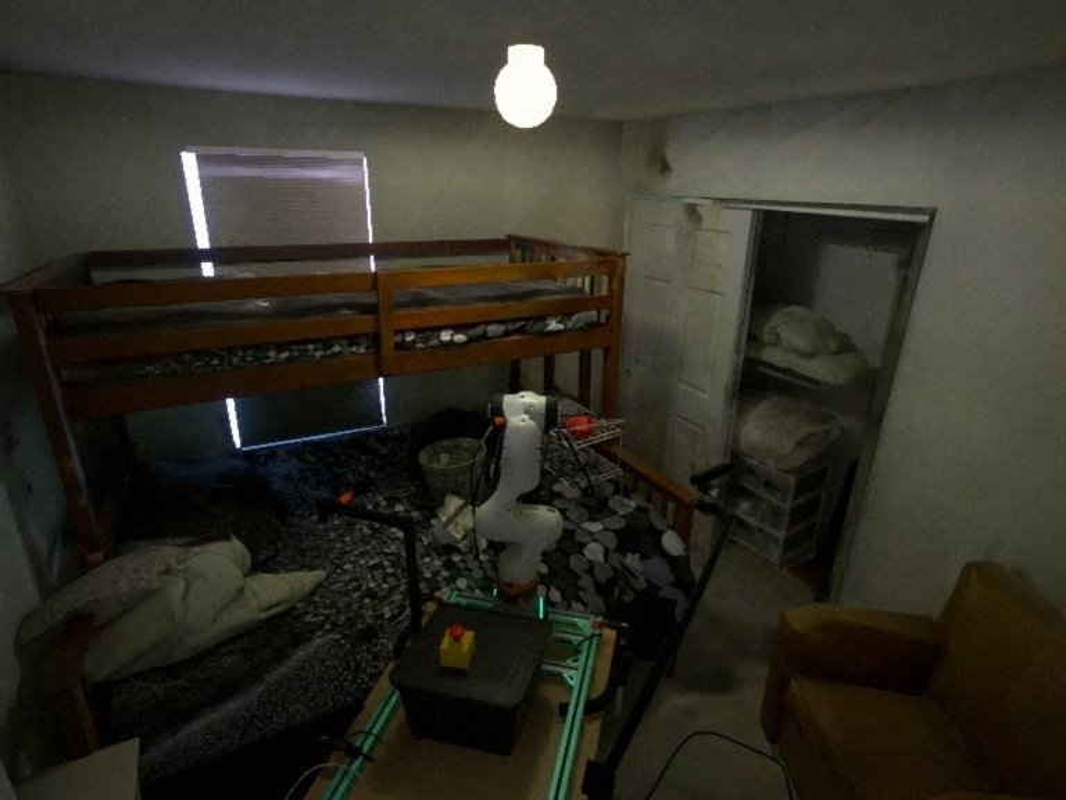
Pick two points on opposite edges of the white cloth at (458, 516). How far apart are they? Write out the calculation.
True span ≈ 16.6 cm
Edge pixels: (452, 544), (462, 500)
Span in pixels = √((462 - 452)² + (544 - 500)²) = 45 px
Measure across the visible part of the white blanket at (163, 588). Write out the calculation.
True span ≈ 36.2 cm
Edge pixels: (150, 547), (187, 658)
Span in pixels = √((187 - 150)² + (658 - 547)²) = 117 px
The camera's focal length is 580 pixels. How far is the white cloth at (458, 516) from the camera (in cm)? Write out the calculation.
Depth = focal length · true span / span in pixels = 580 · 16.6 / 45 = 214.0 cm
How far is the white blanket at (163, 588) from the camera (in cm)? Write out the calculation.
Depth = focal length · true span / span in pixels = 580 · 36.2 / 117 = 179.5 cm
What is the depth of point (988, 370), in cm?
202.7
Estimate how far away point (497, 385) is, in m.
3.677
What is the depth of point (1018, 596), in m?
1.841
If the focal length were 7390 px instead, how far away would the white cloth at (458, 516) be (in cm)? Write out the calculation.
Depth = focal length · true span / span in pixels = 7390 · 16.6 / 45 = 2726.1 cm
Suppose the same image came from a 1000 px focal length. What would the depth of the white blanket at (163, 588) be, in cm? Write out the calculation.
Depth = focal length · true span / span in pixels = 1000 · 36.2 / 117 = 309.4 cm
